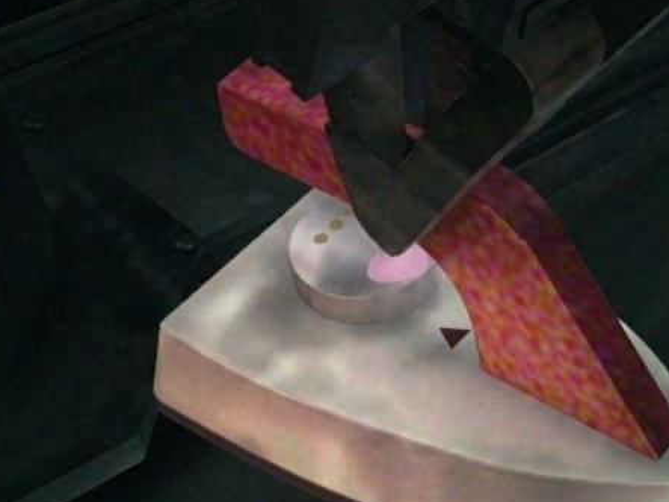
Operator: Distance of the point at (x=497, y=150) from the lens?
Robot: Approximately 237 millimeters.
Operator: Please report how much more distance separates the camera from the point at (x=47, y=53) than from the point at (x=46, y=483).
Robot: Approximately 213 millimeters.
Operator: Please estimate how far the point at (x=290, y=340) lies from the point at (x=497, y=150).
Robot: Approximately 108 millimeters.
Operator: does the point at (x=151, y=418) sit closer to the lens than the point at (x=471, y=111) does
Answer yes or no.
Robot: No.
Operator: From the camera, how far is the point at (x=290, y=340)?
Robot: Approximately 334 millimeters.
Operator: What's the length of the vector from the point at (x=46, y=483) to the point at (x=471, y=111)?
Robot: Approximately 201 millimeters.
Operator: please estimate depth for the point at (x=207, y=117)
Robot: Approximately 595 millimeters.
